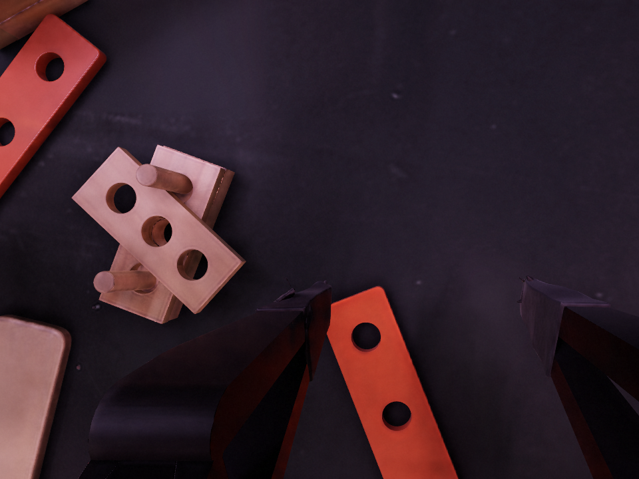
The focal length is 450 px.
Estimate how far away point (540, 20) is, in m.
0.198
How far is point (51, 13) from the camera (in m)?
0.201
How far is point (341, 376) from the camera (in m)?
0.200
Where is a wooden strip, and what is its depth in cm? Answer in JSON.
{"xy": [181, 163], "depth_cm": 18.7}
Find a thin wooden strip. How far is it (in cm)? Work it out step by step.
Pixel: (98, 184)
Opposite edges: (95, 171), (221, 288)
Apparent size = sqrt((221 - 95)^2 + (288 - 171)^2) = 172 px
Physical size ≈ 7.0 cm
Depth = focal length * physical size / apparent size = 450 * 7.0 / 172 = 18.3 cm
